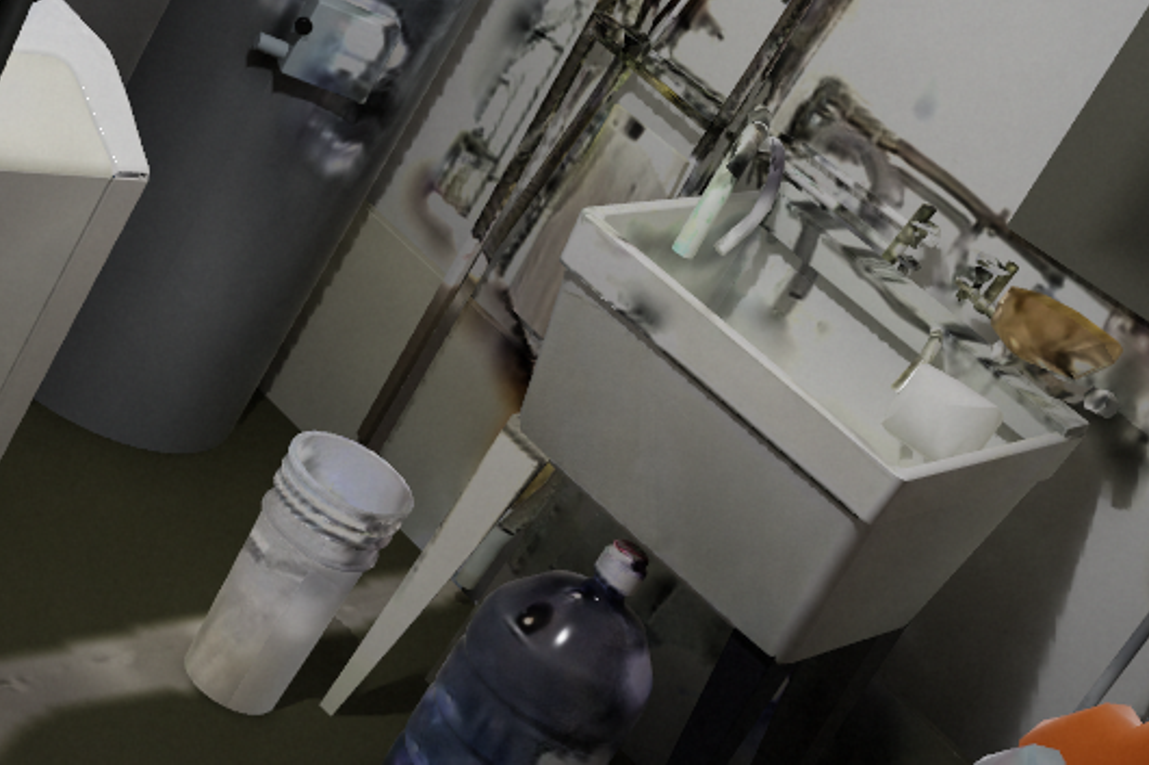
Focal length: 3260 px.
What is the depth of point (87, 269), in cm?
378.4
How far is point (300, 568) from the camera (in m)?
4.368
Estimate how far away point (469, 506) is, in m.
4.429
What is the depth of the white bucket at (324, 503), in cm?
445.8
